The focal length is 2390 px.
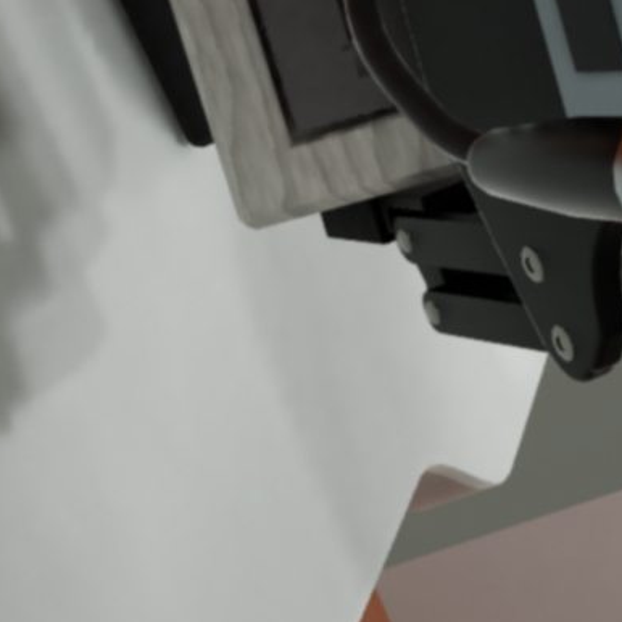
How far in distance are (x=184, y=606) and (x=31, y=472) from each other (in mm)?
44

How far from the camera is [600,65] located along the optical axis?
0.25 meters

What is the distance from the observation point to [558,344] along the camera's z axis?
0.29m

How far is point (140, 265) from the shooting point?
1.250 ft

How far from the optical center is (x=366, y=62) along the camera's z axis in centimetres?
21.2

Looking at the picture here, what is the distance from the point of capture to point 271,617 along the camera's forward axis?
1.251ft

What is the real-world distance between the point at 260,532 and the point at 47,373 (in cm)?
7.1

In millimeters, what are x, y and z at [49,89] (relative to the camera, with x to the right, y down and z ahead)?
(-40, -34, 370)

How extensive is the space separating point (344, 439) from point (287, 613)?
2.68 inches

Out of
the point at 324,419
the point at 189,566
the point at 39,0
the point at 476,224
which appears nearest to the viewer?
the point at 476,224

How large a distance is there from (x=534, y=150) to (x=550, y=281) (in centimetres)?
10.1

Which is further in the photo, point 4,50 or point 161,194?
point 161,194

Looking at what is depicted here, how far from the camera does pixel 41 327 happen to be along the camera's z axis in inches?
13.18

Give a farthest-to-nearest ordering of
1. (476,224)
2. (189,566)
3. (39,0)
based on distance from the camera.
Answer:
(39,0) > (189,566) > (476,224)

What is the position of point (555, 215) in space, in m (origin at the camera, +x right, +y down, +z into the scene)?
(0.028, -0.011, 0.277)

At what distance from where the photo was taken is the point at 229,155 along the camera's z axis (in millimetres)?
324

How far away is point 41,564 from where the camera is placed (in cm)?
30.8

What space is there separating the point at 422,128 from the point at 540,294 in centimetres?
8.8

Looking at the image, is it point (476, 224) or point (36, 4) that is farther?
point (36, 4)

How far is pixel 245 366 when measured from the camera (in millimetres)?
412

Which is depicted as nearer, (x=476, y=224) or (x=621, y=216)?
(x=621, y=216)

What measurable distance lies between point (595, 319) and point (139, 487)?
9.5 centimetres

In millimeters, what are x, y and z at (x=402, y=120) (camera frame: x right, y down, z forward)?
(12, -26, 321)
